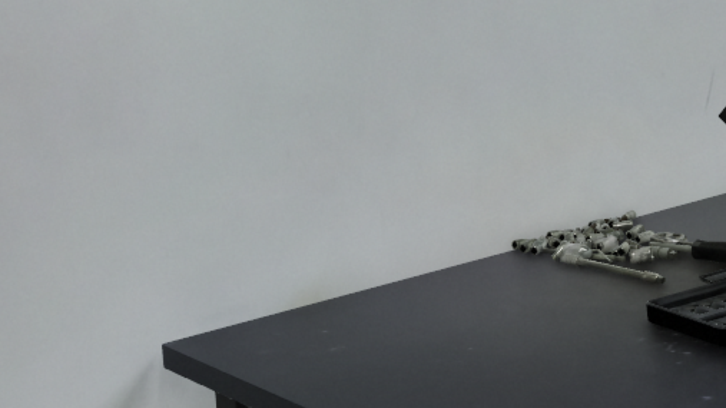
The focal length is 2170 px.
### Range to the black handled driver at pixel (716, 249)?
approximately 2.31 m

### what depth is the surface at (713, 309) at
approximately 2.12 m

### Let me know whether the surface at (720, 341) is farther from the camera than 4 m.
nope

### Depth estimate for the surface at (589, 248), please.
approximately 2.36 m

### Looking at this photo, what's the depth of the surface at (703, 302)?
approximately 2.16 m

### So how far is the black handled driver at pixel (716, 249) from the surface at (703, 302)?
approximately 0.16 m

